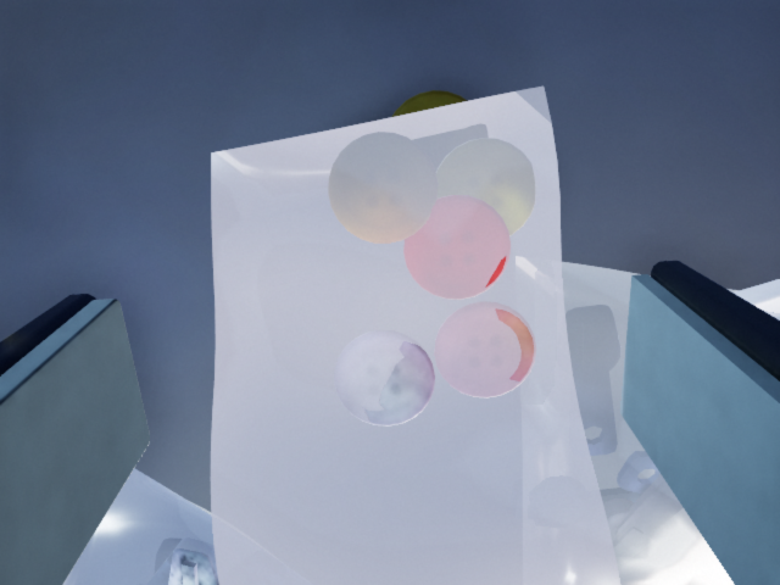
Question: need to line the fingers up with the spot at <90, 244>, which way, left or right?
Answer: Left

Question: How far should the hand move laterally to line up with the button packet @ <361, 385>?
Answer: Left 0.3 centimeters

Question: What lateral offset separates the spot at <505, 88> from the gripper's fingertips?
Answer: Right 1.8 centimeters

Question: Gripper vs the spot at <505, 88> in the camera picture: move up or move down to point straight at it?
Answer: Up

Question: Does the end effector have to travel left to line up with the spot at <597, 53>?
Answer: No

Question: How far past the fingertips, in the pointing direction, is the button packet @ <361, 385>?
Answer: 0.8 centimeters

Question: What distance along the pointing axis separates the jaws from the spot at <597, 53>?
Answer: 1.9 centimeters

